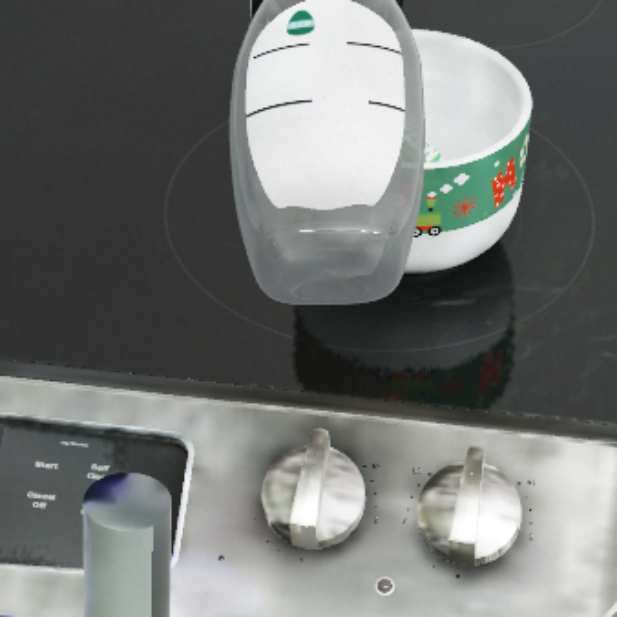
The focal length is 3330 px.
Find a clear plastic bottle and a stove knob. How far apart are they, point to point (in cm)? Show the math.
Clear plastic bottle: at (313, 230), depth ≈ 148.7 cm
Stove knob: at (316, 499), depth ≈ 161.6 cm
Gap across the image ≈ 12.1 cm
Depth gap = 161.6 − 148.7 = 12.9 cm
Distance = √(gap across the image² + depth gap²) = √(12.1² + 12.9²) = 17.7 cm
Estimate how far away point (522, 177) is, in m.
1.744
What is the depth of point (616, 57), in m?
1.911
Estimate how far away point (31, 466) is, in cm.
167.4
